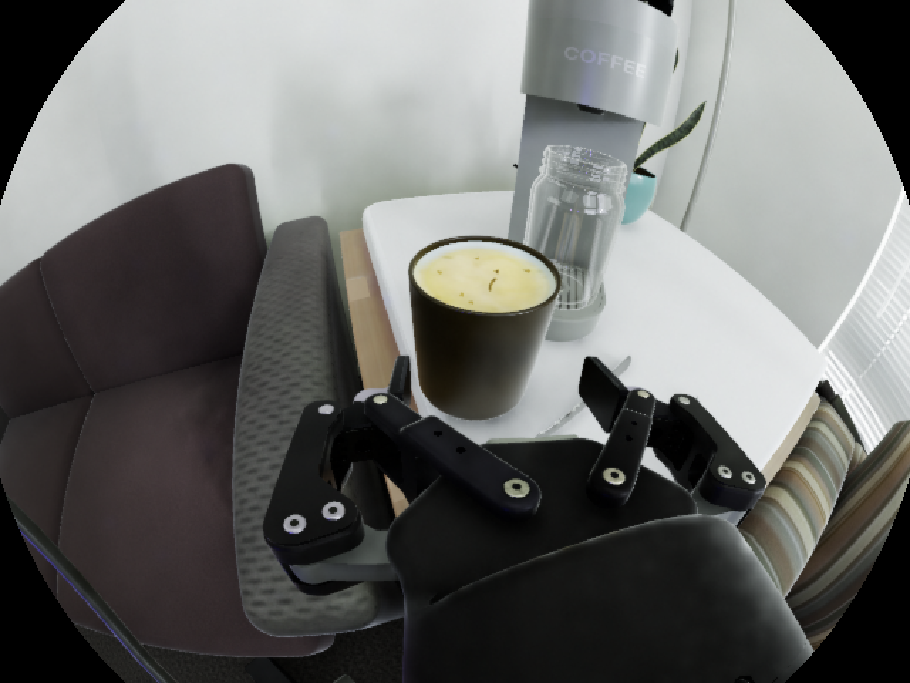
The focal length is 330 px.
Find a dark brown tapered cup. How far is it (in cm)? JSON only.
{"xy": [481, 332], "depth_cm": 16.0}
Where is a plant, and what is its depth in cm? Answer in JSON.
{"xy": [641, 178], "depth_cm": 42.2}
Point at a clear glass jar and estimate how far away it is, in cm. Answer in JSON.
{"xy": [570, 241], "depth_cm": 22.5}
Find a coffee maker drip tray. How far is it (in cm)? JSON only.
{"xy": [586, 326], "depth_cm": 27.5}
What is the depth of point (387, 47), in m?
0.469
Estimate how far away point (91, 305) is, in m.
0.374
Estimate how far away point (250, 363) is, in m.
0.332
